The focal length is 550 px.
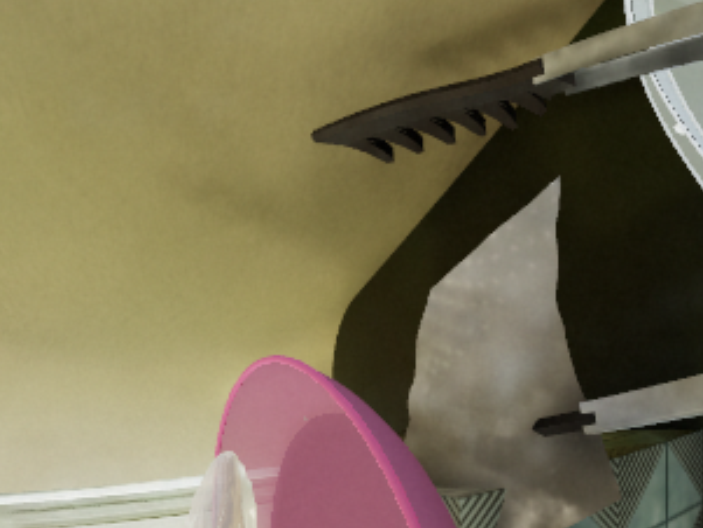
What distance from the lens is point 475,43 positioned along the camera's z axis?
0.742 feet

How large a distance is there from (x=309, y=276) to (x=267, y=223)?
0.257 ft

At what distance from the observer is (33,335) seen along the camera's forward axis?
1.116ft

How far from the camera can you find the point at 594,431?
10.9 centimetres

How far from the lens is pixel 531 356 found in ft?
0.411

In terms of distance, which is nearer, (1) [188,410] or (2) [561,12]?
(2) [561,12]

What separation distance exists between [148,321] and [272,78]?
8.85 inches

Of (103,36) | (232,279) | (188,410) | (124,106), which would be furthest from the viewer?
(188,410)

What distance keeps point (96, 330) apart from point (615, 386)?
0.332 meters

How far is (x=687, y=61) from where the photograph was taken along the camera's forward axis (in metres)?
0.101

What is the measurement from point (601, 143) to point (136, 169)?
208 mm

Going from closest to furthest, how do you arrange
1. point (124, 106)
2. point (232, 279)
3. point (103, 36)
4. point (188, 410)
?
point (103, 36)
point (124, 106)
point (232, 279)
point (188, 410)

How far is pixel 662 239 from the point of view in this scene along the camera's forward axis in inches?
7.79

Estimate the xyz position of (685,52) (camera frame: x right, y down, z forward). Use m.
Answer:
(0.074, -0.049, 0.101)

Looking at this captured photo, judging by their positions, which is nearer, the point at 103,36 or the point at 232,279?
the point at 103,36

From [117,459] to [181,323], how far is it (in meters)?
0.470

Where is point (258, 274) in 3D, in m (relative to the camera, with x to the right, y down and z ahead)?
(-0.061, 0.007, 0.356)

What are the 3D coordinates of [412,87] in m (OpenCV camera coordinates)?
(0.030, -0.080, 0.243)

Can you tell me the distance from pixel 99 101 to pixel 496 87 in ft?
0.491

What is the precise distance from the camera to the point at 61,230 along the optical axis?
0.842 feet

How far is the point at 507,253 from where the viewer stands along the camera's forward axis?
12.8 cm

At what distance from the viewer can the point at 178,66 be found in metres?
0.197

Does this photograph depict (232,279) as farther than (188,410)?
No
